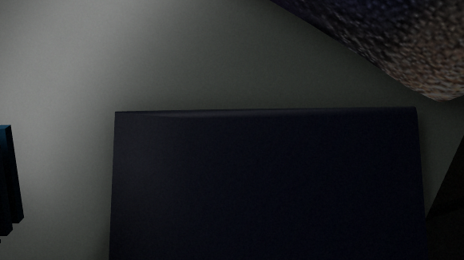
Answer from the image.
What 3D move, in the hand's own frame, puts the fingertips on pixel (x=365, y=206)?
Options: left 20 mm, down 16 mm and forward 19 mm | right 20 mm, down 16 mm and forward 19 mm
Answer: right 20 mm, down 16 mm and forward 19 mm
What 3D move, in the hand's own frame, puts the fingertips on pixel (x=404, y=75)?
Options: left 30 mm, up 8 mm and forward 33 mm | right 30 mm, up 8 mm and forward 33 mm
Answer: right 30 mm, up 8 mm and forward 33 mm
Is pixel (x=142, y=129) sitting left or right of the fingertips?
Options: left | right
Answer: left
